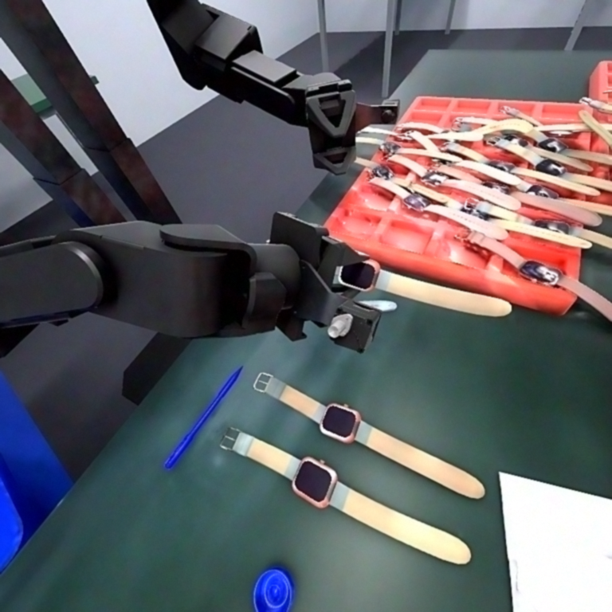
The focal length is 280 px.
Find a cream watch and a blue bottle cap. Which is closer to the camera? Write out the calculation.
Cream watch: pixel (370, 272), depth ≈ 29.9 cm
Blue bottle cap: pixel (277, 592), depth ≈ 25.4 cm
Depths: 25.4 < 29.9
Answer: blue bottle cap
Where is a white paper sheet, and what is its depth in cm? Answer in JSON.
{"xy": [570, 523], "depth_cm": 25.3}
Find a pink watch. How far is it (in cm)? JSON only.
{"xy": [554, 275], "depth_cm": 36.3}
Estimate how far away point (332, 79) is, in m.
0.442
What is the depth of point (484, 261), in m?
0.412
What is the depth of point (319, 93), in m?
0.400
